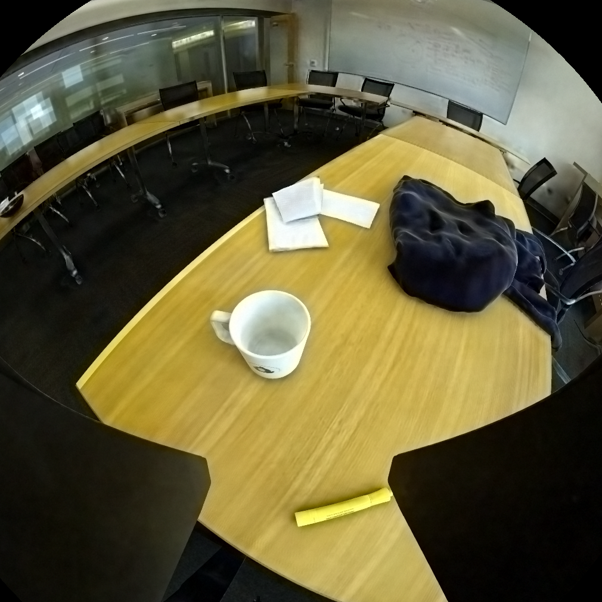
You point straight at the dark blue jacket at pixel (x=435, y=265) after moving 9.9 in to the right and 3.7 in up.
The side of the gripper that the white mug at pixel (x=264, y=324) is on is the left.
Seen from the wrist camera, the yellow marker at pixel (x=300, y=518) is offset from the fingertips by 0.3 in to the right.
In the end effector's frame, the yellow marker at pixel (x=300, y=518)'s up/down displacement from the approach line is 7.8 in down.
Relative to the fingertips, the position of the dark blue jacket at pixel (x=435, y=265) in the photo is higher.
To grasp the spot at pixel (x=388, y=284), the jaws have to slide right.
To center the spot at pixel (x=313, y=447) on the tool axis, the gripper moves 1.0 in to the right and 5.7 in down.
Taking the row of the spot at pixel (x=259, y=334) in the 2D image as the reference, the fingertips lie below it.
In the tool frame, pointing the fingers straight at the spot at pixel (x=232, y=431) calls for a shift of 3.1 in to the left and 5.2 in down.
